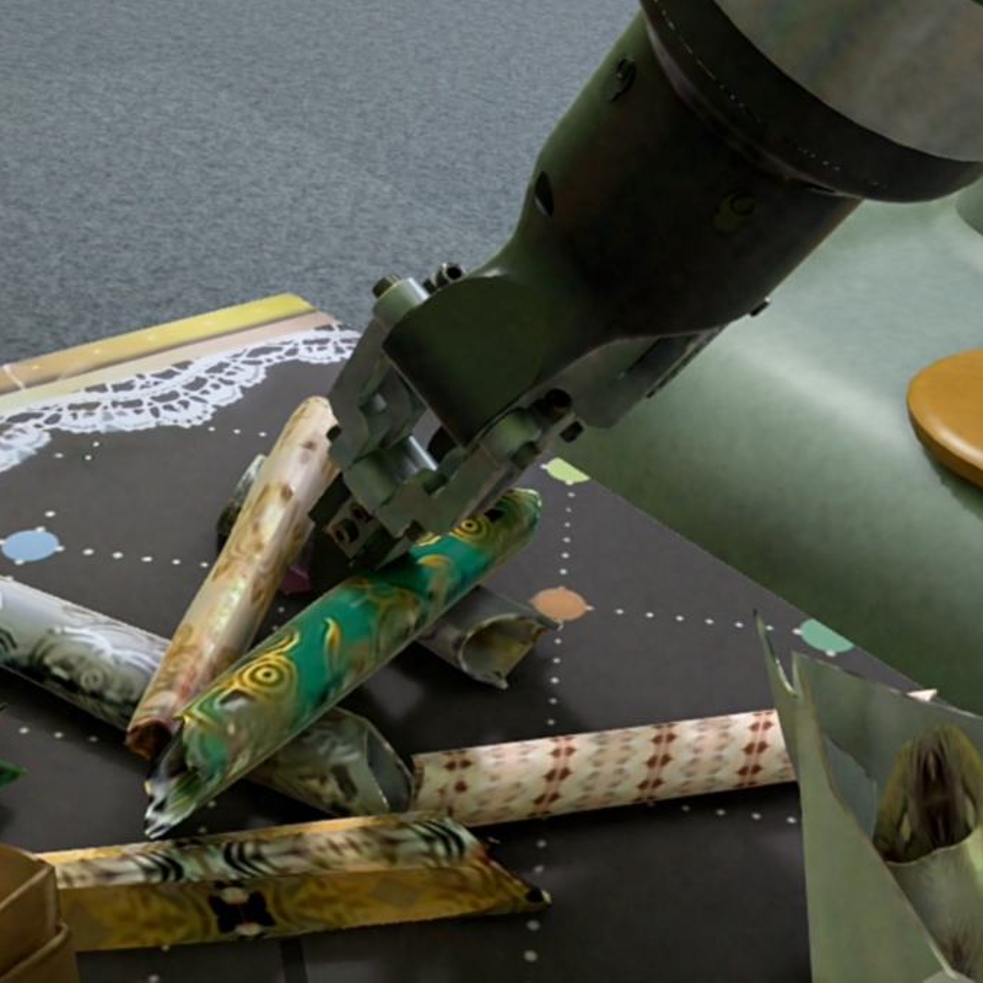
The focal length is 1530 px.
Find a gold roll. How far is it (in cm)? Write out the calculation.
Pixel: (267, 890)
Edge pixels: (288, 825), (299, 933)
Size in the image = √((299 − 288)² + (933 − 825)²) = 109 px
True size ≈ 2.0 cm
Depth = focal length × true size ÷ size in the image = 1530 × 2.0 ÷ 109 = 28.1 cm
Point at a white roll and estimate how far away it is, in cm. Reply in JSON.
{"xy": [55, 638], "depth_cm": 33.6}
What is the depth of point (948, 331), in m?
0.527
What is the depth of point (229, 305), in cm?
110.0
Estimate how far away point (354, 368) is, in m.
0.289
